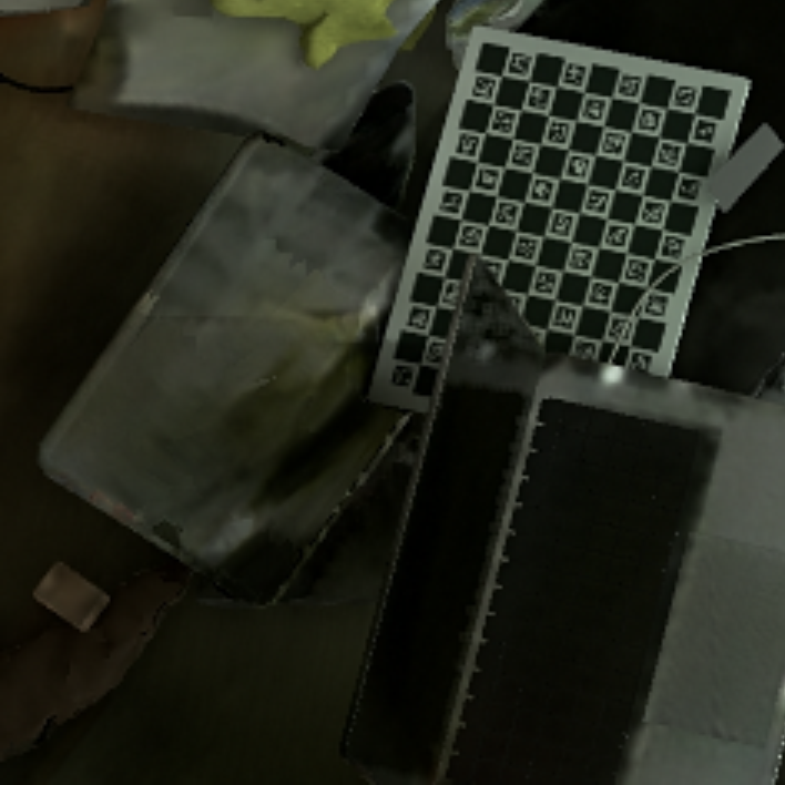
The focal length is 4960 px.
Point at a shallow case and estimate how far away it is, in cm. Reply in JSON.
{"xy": [224, 330], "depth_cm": 349.1}
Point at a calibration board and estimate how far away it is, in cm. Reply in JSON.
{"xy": [533, 184], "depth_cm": 349.8}
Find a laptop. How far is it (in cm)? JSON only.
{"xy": [653, 557], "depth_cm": 342.4}
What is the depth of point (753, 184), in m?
3.488
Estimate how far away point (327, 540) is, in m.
3.498
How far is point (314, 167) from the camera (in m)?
3.524
